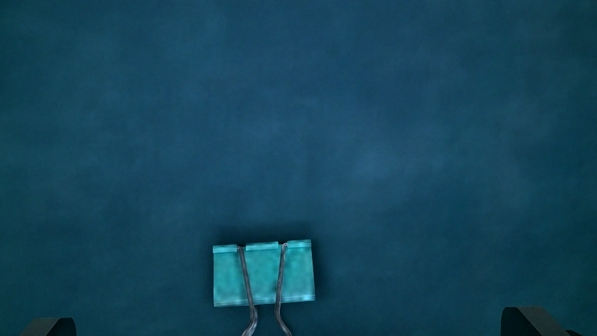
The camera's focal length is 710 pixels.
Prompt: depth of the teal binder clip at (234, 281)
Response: 223 millimetres

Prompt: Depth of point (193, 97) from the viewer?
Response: 224 millimetres

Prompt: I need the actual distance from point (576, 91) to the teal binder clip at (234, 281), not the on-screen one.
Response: 126 millimetres

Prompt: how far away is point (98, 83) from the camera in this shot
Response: 222 millimetres

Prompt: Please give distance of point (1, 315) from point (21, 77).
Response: 79 millimetres

